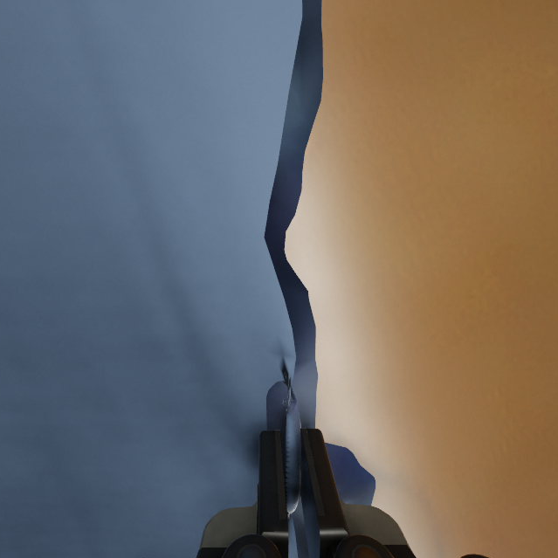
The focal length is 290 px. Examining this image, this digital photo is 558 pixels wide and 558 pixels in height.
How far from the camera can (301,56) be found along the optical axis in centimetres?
10.0

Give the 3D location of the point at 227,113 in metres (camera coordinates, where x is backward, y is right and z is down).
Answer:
(-0.097, -0.018, -0.055)

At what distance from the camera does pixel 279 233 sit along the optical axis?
0.332 feet

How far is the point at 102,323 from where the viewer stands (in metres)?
0.101

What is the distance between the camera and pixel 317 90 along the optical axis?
0.324 ft

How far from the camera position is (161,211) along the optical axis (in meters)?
0.098

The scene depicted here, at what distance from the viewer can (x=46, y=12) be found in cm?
9.5

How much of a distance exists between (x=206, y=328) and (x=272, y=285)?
0.092 ft

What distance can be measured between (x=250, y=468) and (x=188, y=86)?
5.33 inches

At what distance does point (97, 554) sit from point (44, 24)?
0.634 ft

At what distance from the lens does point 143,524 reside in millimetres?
104

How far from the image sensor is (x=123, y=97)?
0.097 metres

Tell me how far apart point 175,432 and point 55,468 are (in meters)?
0.050

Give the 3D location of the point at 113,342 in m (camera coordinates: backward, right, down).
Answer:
(-0.101, -0.061, 0.023)

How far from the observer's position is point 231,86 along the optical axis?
96 mm

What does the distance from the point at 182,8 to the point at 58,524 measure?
192 millimetres

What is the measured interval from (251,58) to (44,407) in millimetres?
144

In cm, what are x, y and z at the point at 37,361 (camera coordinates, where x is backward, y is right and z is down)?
(-10.2, -9.0, 3.1)
